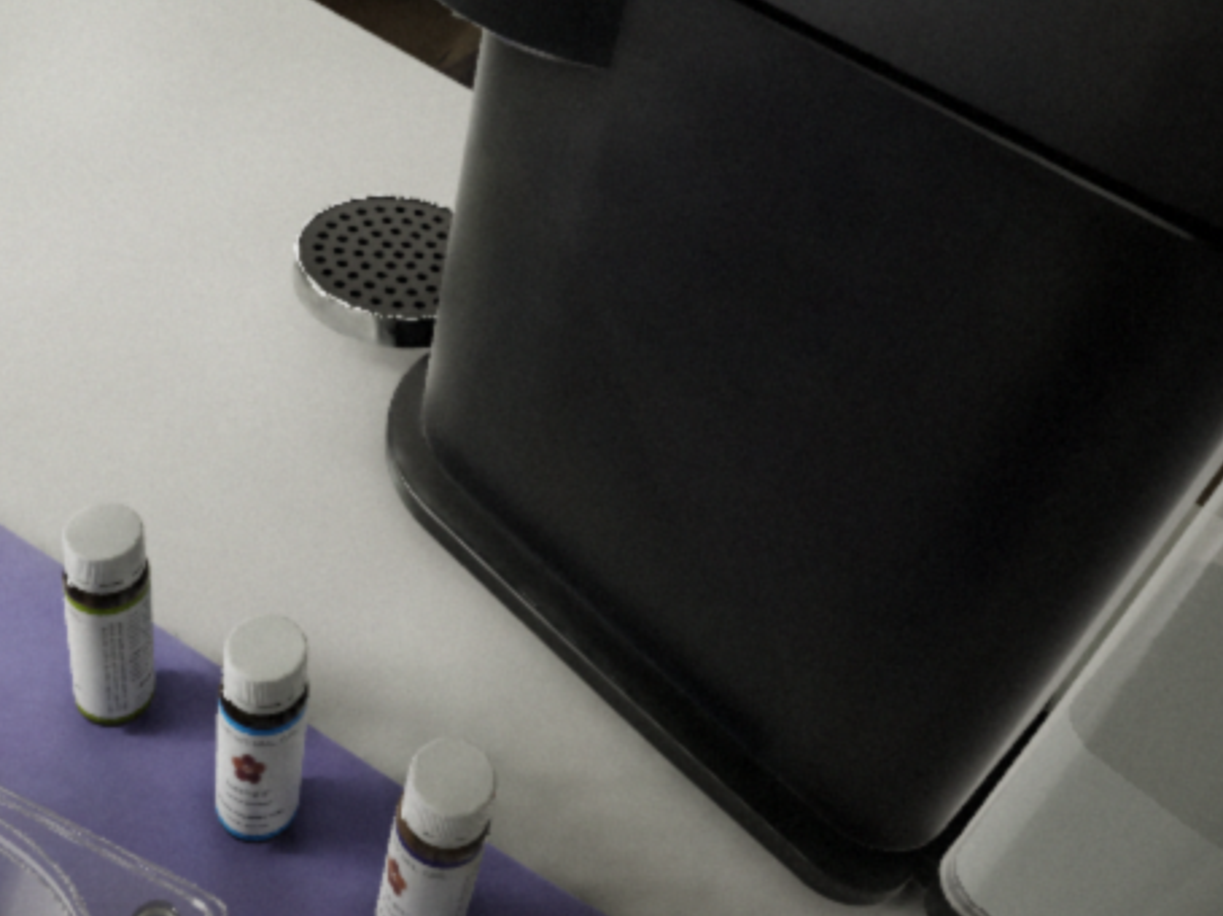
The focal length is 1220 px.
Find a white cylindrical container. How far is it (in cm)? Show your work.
Position in the image: (410, 898)
Edges: (385, 872), (471, 896)
Size in the image = sqrt((471 - 385)^2 + (896 - 872)^2) = 89 px
True size ≈ 2.3 cm
Distance = focal length * true size / size in the image = 1220 * 2.3 / 89 = 31.5 cm
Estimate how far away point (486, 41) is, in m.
0.37
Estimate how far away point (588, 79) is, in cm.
33.3
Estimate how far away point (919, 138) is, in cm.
26.8
